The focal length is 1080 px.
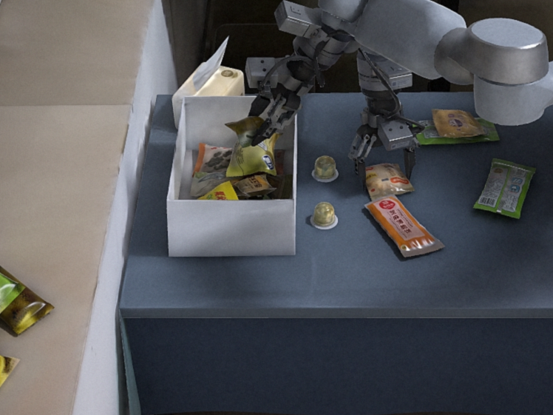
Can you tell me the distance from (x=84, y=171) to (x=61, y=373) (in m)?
0.441

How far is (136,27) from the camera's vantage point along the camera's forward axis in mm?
2138

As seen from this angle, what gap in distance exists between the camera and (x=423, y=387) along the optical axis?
1.839 meters

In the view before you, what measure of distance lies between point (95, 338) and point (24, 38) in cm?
79.2

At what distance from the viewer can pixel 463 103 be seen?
6.983 ft

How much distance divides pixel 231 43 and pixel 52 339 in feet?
6.030

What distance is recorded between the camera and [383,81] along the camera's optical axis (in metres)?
1.726

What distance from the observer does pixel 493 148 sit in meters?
2.017

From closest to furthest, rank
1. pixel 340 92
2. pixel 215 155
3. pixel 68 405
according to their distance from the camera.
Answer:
pixel 68 405, pixel 215 155, pixel 340 92

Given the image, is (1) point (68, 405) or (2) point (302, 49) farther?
(2) point (302, 49)

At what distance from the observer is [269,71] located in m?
1.655

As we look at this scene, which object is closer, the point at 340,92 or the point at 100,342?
the point at 100,342

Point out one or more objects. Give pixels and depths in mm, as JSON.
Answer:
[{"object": "orange snack pack", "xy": [397, 214], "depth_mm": 1854}, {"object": "jelly cup", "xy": [330, 172], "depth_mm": 1944}, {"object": "green snack pack", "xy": [495, 198], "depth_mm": 1875}, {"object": "beige cracker pack", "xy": [398, 183], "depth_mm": 1921}, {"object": "golden brown cracker pack", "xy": [470, 127], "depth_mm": 2022}, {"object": "olive yellow small bag", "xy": [245, 137], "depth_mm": 1777}]

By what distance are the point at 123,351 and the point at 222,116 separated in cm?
47.0

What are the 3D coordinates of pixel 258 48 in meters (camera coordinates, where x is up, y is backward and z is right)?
(0.468, -3.176, -0.053)

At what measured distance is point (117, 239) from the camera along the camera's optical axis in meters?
1.762

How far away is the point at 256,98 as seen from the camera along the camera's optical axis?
178.8 cm

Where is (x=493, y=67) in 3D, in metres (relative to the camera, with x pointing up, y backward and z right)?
(0.171, -1.316, 0.265)
